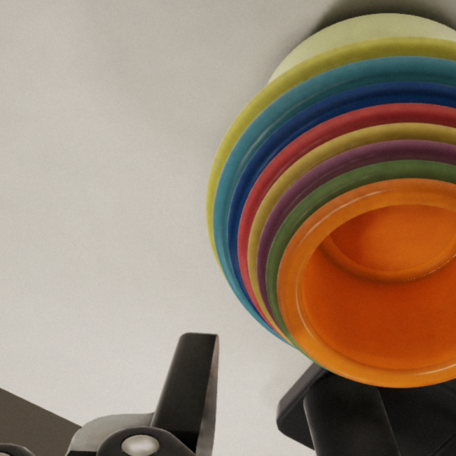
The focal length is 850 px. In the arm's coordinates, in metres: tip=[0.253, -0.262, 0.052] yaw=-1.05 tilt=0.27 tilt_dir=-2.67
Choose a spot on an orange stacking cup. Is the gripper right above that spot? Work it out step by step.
Orange stacking cup: at (367, 259)
Going straight down, the gripper lands at: (405, 266)
Offset right in the picture ≈ -0.008 m
Offset up in the picture ≈ 0.001 m
Picture right, in the arm's axes = (cos(yaw), sin(yaw)) = (cos(-1.05), sin(-1.05)) = (0.498, -0.867)
Picture up, in the arm's axes = (-sin(yaw), cos(yaw)) = (0.867, 0.498)
Move = offset right × picture right + offset up × picture up = -0.008 × (0.498, -0.867) + 0.001 × (0.867, 0.498) = (-0.003, 0.007) m
New position = tip + move = (0.253, -0.262) + (-0.003, 0.007) = (0.250, -0.255) m
Distance to move = √((-0.003)² + 0.007²) = 0.008 m
Lined up (within 0.02 m)? 0.008 < 0.02, so yes
